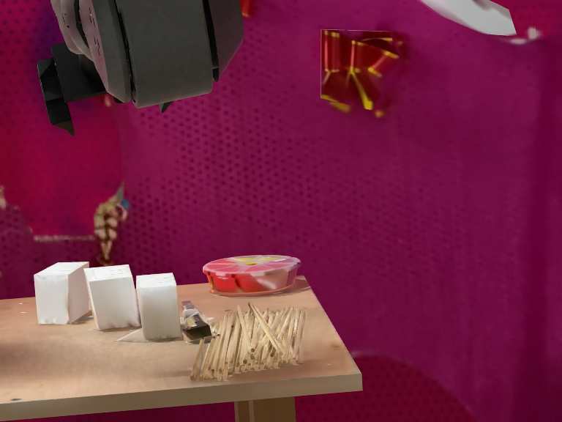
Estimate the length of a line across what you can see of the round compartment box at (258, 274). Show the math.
Actual size ≈ 10.0 cm
Edges: (205, 274), (296, 274)
Apparent size = 296 - 205 = 91 px
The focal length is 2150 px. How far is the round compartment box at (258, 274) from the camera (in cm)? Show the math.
Distance from the camera = focal length · actual size / apparent size = 2150 · 10.0 / 91 = 236.3 cm
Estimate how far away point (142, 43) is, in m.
1.475
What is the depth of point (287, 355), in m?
2.017
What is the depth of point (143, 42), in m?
1.475
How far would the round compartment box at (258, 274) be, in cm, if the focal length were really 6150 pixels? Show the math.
Distance from the camera = focal length · actual size / apparent size = 6150 · 10.0 / 91 = 675.8 cm
